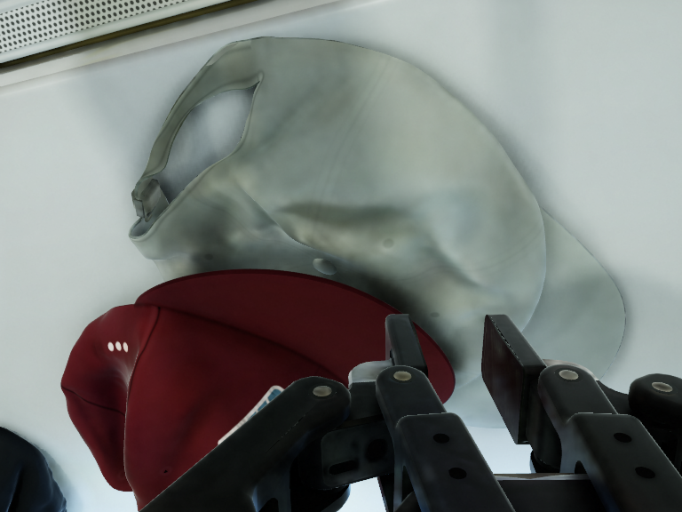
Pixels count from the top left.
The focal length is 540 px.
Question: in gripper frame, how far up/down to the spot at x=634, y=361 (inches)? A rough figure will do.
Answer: Down: 3 inches

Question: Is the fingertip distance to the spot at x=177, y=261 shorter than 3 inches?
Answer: Nope

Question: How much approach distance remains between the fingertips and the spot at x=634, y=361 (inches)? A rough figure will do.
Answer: Approx. 6 inches

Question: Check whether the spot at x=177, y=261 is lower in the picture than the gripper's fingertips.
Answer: Nope

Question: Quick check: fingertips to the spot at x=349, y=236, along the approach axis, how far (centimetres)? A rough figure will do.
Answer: Approx. 9 centimetres

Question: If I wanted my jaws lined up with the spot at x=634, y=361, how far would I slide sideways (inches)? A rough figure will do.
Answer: Right: 6 inches

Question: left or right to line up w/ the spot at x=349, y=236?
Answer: Left

